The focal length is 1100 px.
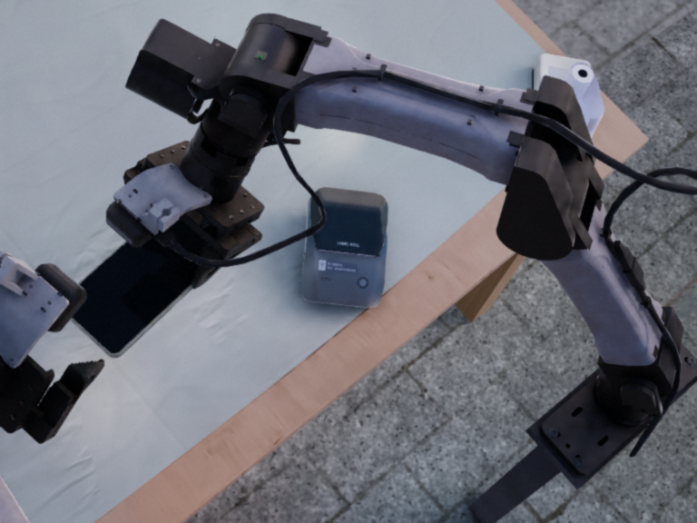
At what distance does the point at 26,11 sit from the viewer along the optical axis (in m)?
1.28

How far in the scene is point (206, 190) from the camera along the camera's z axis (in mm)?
969

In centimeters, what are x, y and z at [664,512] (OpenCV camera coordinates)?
(48.9, 38.8, 169.5)

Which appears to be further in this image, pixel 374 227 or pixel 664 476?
pixel 664 476

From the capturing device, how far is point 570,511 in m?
1.67

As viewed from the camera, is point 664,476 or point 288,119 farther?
point 664,476

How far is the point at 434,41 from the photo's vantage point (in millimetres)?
1363

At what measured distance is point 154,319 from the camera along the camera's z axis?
101.9 cm

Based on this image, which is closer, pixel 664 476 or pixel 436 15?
pixel 436 15

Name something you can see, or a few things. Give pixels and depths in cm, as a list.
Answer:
- gray portable printer (347,251): 116.1 cm

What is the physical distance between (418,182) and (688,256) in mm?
823

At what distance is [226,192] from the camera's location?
977 millimetres

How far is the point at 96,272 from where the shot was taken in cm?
103.2

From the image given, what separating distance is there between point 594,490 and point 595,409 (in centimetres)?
57.5

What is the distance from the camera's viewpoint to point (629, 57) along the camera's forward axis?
2083 mm

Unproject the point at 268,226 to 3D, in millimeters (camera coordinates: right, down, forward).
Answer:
(-89, -39, 1211)

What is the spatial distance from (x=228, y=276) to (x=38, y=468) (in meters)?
0.28

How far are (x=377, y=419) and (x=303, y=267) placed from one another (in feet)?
1.89
